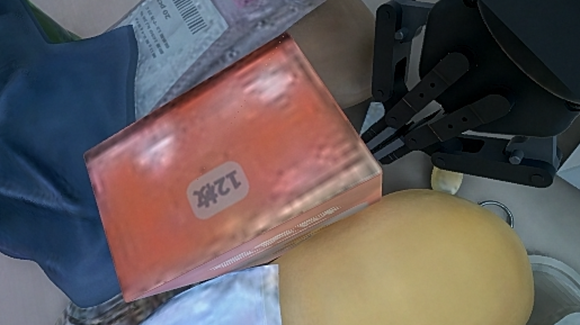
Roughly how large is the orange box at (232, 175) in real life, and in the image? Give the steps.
Physical size ≈ 9.6 cm
Opposite edges: (110, 249), (342, 110)
Apparent size = √((342 - 110)² + (249 - 110)²) = 270 px
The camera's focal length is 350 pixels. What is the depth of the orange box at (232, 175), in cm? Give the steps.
Distance from the camera = focal length · physical size / apparent size = 350 · 9.6 / 270 = 12.4 cm
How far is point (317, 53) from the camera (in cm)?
22.9
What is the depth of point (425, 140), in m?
0.21
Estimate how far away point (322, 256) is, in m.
0.19
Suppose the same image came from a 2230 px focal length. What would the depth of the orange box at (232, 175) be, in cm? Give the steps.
Distance from the camera = focal length · physical size / apparent size = 2230 · 9.6 / 270 = 79.3 cm
